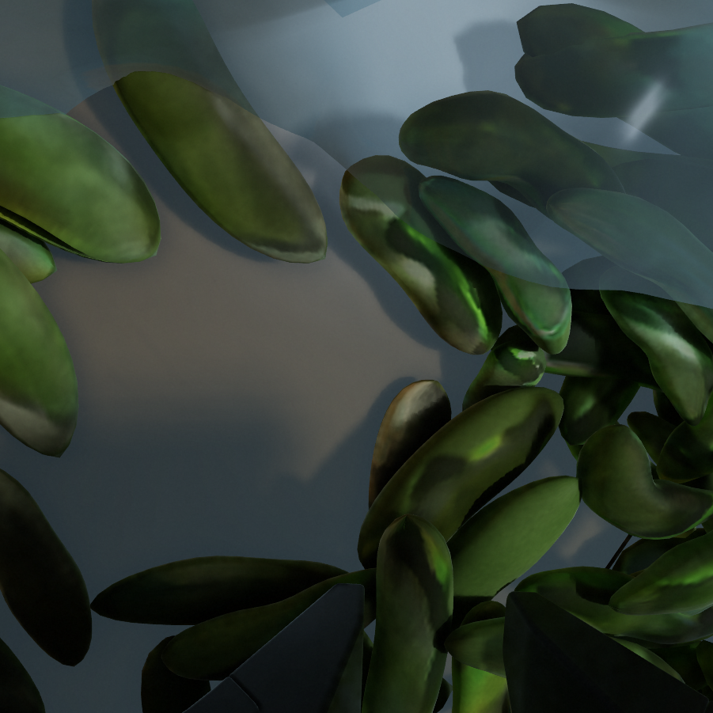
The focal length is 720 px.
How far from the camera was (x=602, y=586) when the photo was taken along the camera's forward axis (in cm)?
12.6

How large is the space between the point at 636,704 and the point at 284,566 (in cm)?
7.6

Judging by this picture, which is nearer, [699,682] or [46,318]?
[46,318]

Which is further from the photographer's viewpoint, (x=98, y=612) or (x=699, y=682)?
(x=699, y=682)

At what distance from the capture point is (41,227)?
0.320 ft

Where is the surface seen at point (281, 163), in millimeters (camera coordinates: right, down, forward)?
(-11, -29, 109)

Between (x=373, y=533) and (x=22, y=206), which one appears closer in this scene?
(x=22, y=206)

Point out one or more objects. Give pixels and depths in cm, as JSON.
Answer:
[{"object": "green elongated plant", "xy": [414, 660], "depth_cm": 12.7}]

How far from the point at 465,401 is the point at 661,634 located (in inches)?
2.24

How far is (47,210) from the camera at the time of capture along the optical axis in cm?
9.6

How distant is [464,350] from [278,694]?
80 millimetres

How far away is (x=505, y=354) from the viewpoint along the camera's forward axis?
0.431ft

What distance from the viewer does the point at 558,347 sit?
12.3 centimetres

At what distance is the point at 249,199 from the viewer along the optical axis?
0.108 m

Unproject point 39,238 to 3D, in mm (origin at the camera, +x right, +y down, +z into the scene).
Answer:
(-45, -17, 102)

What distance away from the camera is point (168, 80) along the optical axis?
99 millimetres

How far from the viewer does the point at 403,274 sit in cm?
12.3
